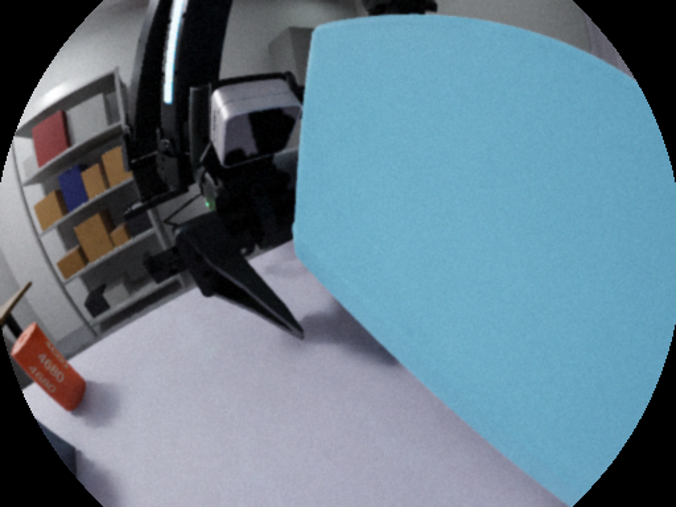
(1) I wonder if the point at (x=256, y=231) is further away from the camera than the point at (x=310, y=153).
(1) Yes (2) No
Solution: 1
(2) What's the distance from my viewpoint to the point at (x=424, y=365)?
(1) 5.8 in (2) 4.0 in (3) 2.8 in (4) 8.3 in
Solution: 3
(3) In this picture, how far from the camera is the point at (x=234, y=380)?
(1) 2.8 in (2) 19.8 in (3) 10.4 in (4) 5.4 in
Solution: 4
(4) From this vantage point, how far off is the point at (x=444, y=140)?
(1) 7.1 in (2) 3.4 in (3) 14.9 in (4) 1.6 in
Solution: 4
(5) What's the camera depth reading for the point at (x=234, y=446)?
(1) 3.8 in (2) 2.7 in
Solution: 1
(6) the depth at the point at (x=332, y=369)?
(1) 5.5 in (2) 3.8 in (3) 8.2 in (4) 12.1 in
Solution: 1
